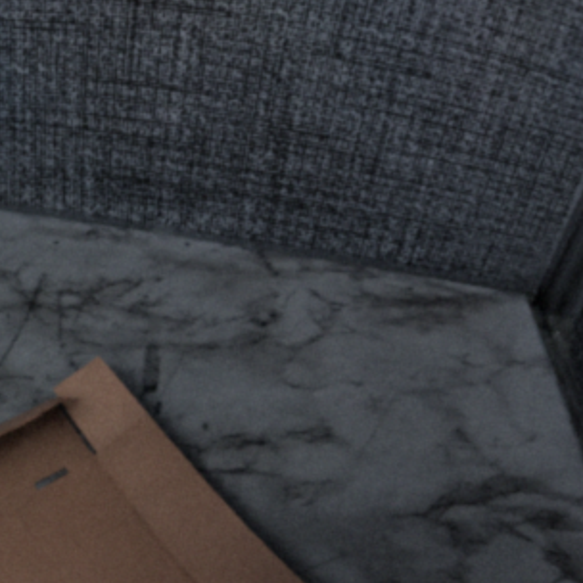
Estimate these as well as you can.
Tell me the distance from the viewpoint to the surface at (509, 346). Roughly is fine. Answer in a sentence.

The camera sees the surface at (509, 346) at a depth of 0.43 m.

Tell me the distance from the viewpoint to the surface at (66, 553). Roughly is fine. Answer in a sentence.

The camera sees the surface at (66, 553) at a depth of 0.25 m.

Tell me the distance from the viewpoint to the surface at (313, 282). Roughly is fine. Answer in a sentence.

The camera sees the surface at (313, 282) at a depth of 0.45 m.

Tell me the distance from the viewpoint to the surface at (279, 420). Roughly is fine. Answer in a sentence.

The camera sees the surface at (279, 420) at a depth of 0.34 m.

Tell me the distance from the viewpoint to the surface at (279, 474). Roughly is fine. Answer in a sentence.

The camera sees the surface at (279, 474) at a depth of 0.31 m.

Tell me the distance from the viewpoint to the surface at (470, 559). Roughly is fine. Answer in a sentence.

The camera sees the surface at (470, 559) at a depth of 0.28 m.

